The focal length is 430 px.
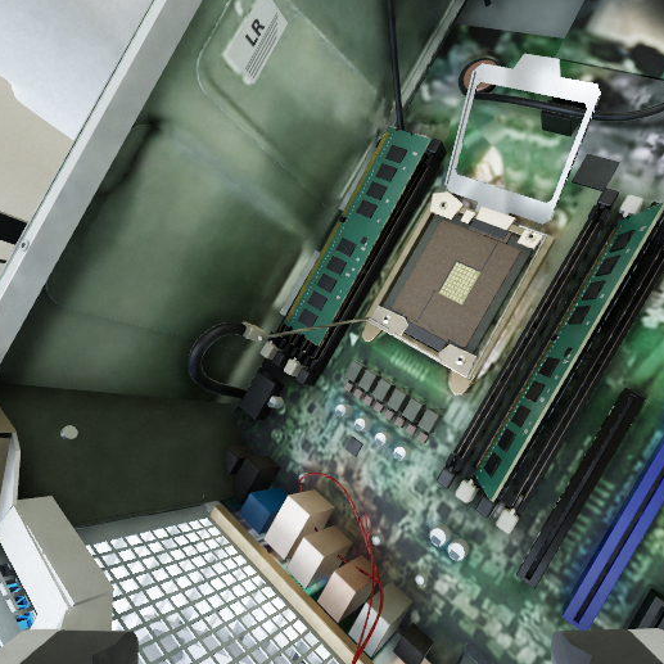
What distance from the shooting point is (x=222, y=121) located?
192 mm

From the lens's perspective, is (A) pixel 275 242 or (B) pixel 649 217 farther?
(A) pixel 275 242

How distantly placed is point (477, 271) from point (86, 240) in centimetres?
17.6

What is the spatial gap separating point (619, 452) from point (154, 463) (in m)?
0.211

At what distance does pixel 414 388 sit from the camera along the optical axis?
22.9 cm

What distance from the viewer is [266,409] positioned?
26.6cm

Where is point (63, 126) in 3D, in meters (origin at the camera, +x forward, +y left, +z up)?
(0.364, 0.213, 0.165)

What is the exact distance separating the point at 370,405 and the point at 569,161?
0.154 meters

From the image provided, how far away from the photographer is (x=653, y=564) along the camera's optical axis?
6.52 inches

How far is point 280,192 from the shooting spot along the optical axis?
9.23 inches

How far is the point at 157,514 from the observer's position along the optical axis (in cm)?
20.4

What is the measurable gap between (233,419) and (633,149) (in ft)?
0.873

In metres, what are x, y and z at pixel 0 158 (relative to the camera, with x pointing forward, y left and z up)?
(1.029, 0.736, 0.389)

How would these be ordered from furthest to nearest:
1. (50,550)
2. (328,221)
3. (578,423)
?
1. (328,221)
2. (578,423)
3. (50,550)

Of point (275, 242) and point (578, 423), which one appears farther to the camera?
point (275, 242)

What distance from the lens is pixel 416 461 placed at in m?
0.221

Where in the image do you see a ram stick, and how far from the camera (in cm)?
(361, 224), 25.2 cm

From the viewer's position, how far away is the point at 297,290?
277 mm
